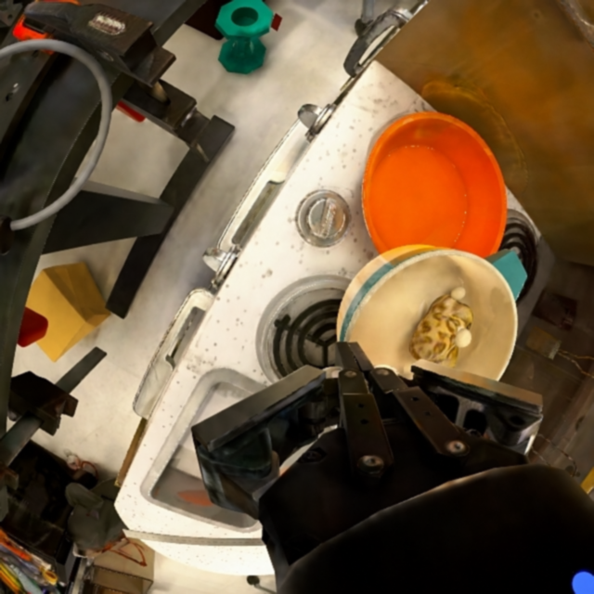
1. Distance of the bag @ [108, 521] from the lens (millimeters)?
738 mm.
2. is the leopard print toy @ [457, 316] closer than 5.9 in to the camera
No.
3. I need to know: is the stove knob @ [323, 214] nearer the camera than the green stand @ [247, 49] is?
Yes.
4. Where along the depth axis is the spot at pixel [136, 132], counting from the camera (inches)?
27.2 in.
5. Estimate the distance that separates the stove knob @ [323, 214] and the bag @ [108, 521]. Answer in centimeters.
120.3 cm.
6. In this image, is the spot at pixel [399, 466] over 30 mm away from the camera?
Yes.
